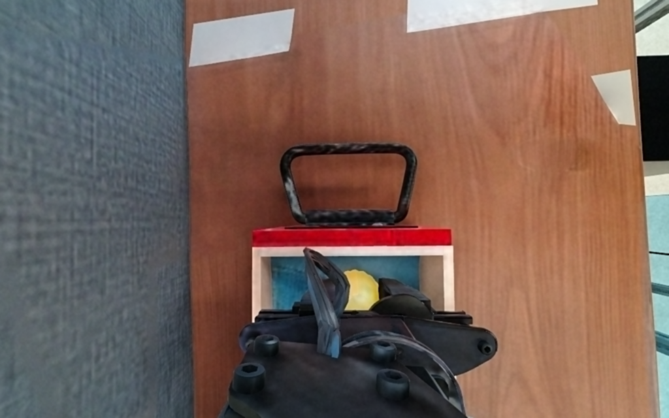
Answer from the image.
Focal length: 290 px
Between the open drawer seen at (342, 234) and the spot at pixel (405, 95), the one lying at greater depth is the spot at pixel (405, 95).
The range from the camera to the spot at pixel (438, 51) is 24.5 cm.
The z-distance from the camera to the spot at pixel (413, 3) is 24.6 cm.
